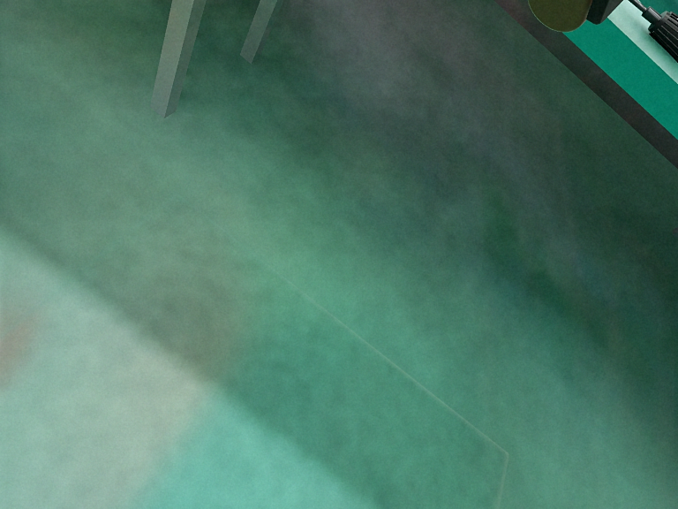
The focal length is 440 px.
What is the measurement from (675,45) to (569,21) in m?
0.348

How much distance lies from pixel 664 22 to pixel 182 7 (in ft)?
2.480

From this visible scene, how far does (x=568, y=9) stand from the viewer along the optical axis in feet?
0.329

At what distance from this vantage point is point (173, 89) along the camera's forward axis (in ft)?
3.123

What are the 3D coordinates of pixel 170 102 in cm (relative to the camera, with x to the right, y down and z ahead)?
(-37.3, -33.7, 98.1)

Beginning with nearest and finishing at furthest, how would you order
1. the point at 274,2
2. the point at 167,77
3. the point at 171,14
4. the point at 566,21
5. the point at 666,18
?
the point at 566,21 → the point at 666,18 → the point at 171,14 → the point at 167,77 → the point at 274,2

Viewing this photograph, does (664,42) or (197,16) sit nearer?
(664,42)

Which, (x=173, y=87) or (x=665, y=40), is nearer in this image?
(x=665, y=40)

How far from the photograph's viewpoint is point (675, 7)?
1.295ft

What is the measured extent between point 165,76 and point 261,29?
0.360 m

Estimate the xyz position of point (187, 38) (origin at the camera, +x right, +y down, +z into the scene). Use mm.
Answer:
(-293, -417, 856)

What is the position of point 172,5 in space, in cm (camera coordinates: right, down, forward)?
(-30.5, -45.5, 81.1)

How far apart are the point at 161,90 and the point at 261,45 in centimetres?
38.0

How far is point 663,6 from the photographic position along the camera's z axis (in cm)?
40.1

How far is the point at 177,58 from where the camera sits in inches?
34.84

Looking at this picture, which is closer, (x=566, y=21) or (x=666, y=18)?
(x=566, y=21)

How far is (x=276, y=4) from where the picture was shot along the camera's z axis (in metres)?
1.113

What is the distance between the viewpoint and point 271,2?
1.106 m

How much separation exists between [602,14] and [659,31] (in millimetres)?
347

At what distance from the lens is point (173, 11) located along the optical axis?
81.9cm

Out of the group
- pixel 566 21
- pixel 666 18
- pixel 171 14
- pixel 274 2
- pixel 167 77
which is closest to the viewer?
pixel 566 21

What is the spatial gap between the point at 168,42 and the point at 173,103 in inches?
6.09

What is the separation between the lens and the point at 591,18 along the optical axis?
99mm
